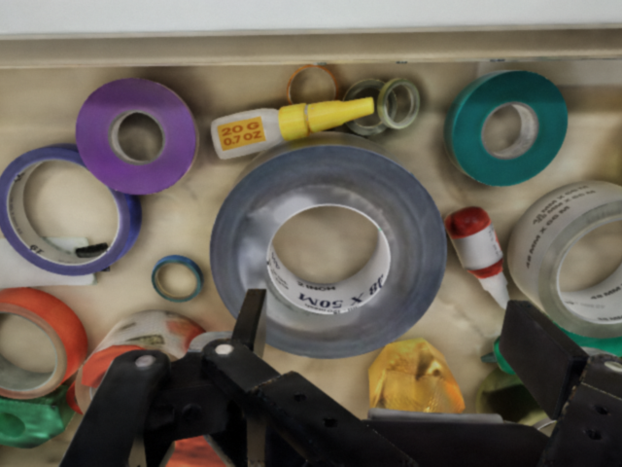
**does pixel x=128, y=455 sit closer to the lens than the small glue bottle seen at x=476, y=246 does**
Yes.

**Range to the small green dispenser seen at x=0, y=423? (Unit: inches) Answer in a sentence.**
The depth of the small green dispenser seen at x=0, y=423 is 14.2 inches.

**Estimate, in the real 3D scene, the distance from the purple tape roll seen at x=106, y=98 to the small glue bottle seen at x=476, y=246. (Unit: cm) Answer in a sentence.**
A straight line from the purple tape roll seen at x=106, y=98 to the small glue bottle seen at x=476, y=246 would be 25.5 centimetres long.

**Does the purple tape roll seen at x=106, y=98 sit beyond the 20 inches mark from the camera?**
No.

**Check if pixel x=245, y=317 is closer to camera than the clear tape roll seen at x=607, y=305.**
Yes.

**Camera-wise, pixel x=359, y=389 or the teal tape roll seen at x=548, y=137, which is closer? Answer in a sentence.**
Of pixel x=359, y=389 and the teal tape roll seen at x=548, y=137, nearest the camera position is the teal tape roll seen at x=548, y=137.

